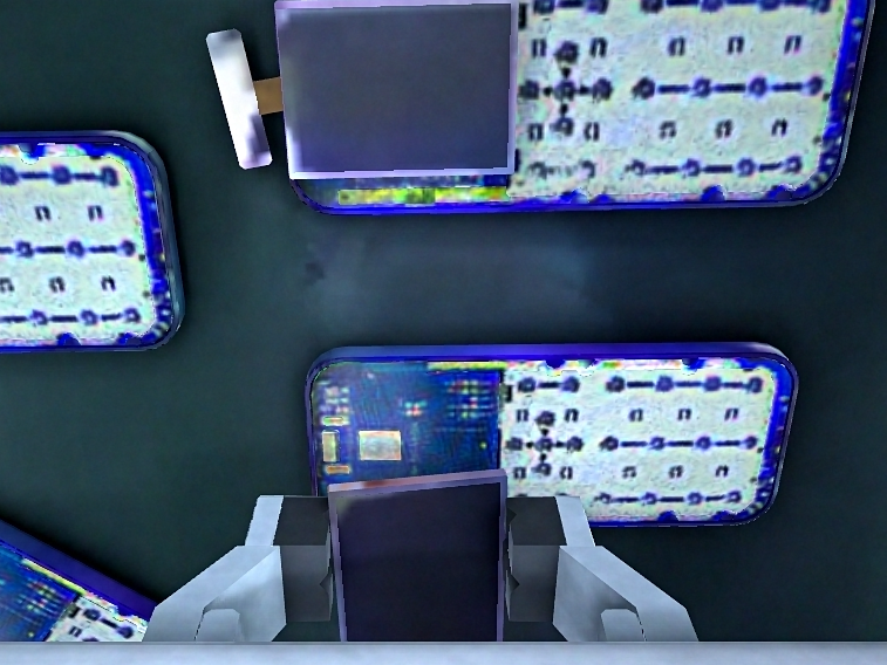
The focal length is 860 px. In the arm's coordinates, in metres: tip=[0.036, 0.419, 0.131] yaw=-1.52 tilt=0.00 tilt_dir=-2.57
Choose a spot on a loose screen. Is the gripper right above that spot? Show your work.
Loose screen: at (403, 57)
Going straight down, the gripper lands at: (418, 428)
Error right in the image ~ -0.003 m
Error up in the image ~ 0.084 m
Image right, in the arm's axes = (cos(yaw), sin(yaw)) = (cos(-1.52), sin(-1.52)) = (0.051, -0.999)
Image up, in the arm's axes = (-sin(yaw), cos(yaw)) = (0.999, 0.051)
Move = error right * image right + error up * image up = -0.003 * (0.051, -0.999) + 0.084 * (0.999, 0.051) = (0.084, 0.007) m
Goal = tip + move = (0.036, 0.419) + (0.084, 0.007) = (0.120, 0.426) m
Length of the move = sqrt(0.084**2 + 0.007**2) = 0.084 m
Lined up (within 0.02 m)? 0.084 >= 0.02, so no
